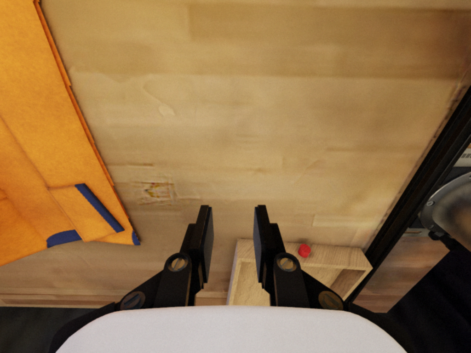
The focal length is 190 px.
How far do I shift left or right to line up with the point at <261, 185>? 3.9 cm to the right
Going 20 cm along the direction the fingers point: short of the point at <261, 185> still? (yes/no) no
What's the sideways correction so the jaws line up with the point at <83, 115>? 17.7 cm to the left
Please estimate the fingertips' distance from the point at <426, 164>. 27.6 cm
